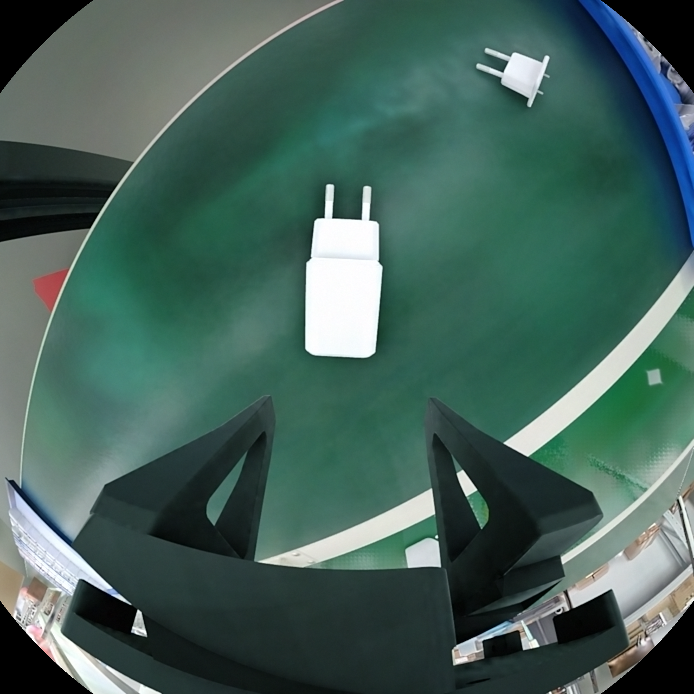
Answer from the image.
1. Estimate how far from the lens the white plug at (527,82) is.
10.4 cm
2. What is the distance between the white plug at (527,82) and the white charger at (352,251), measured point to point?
16.1 cm
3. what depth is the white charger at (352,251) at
14.4 cm
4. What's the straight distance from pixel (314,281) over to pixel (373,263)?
3.0 cm
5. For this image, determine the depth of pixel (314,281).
13.9 cm
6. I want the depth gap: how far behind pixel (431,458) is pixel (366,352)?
4.9 cm
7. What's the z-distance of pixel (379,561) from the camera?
30.1 cm
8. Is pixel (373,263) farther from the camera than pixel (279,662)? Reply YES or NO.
YES
